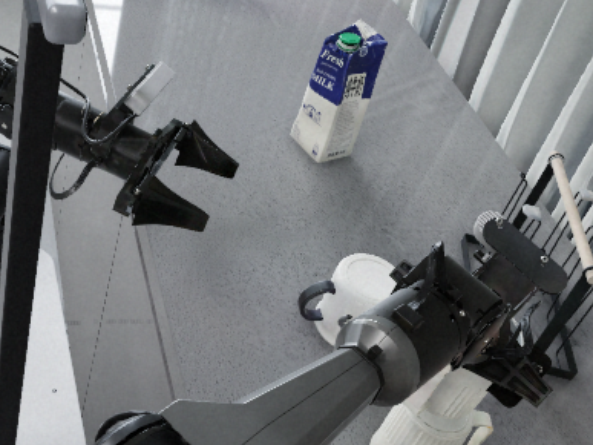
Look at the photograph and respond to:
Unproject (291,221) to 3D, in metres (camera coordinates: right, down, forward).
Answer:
(-0.006, -0.001, 1.149)

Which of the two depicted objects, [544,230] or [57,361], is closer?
[57,361]

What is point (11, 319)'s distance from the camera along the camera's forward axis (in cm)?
64.5

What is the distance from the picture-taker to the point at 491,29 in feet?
4.924

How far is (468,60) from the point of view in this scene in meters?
1.552

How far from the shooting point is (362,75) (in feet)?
3.964

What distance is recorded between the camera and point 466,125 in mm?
1484

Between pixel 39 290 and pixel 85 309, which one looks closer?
pixel 39 290

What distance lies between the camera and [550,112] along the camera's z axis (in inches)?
54.70

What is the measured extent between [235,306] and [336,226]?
9.13 inches

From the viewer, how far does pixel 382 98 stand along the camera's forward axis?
146.9 cm

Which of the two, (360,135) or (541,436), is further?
(360,135)

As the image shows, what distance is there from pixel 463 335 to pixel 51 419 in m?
0.549

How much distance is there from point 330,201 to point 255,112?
0.716ft

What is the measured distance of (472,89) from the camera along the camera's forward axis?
5.189ft

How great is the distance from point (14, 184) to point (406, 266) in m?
0.345

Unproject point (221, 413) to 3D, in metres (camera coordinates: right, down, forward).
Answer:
(-0.038, 0.095, 0.418)
